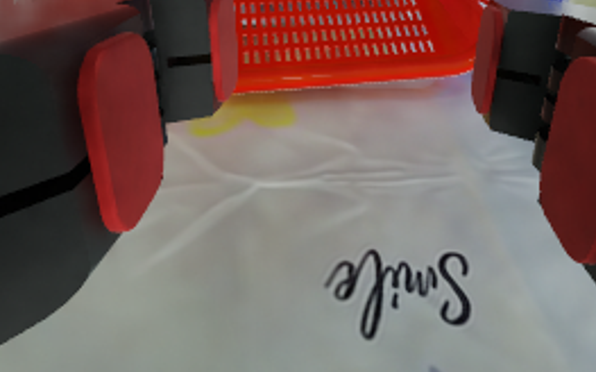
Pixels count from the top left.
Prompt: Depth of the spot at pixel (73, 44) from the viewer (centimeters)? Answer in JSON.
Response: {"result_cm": 6.8}

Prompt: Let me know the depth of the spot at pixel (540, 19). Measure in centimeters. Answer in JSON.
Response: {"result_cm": 10.7}

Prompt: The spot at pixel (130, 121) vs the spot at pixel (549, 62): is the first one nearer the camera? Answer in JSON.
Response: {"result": true}

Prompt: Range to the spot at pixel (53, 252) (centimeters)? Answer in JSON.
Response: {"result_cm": 7.2}

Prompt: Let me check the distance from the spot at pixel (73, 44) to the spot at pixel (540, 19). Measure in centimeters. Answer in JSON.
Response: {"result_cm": 11.1}

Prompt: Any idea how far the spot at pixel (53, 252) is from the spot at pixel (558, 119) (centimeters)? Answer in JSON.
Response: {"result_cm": 9.1}

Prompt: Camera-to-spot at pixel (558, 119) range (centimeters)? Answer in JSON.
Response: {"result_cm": 7.9}

